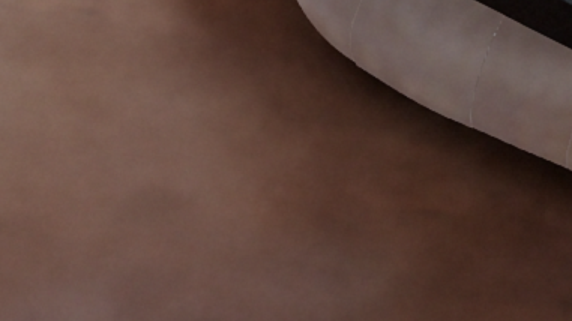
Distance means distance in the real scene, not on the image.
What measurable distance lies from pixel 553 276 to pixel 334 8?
7.5 cm

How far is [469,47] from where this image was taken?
247 millimetres

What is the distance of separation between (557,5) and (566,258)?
0.047 m

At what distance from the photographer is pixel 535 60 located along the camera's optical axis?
0.241m

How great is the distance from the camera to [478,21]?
247 mm

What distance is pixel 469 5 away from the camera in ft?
0.816

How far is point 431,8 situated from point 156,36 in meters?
0.068

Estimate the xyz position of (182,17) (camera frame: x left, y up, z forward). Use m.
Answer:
(0.024, 0.034, 0.290)

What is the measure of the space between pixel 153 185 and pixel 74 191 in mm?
16

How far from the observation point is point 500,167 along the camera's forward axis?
0.251 meters

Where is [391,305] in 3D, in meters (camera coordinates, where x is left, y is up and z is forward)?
(-0.019, -0.026, 0.224)

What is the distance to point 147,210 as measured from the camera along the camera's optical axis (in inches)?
9.54

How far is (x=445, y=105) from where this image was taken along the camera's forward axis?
25.5cm

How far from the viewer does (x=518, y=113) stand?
24.3 cm

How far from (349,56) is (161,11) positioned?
0.051m

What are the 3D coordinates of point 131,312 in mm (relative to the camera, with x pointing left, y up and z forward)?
(28, -28, 223)

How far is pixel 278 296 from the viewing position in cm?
22.6

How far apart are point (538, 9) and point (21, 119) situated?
0.110 m
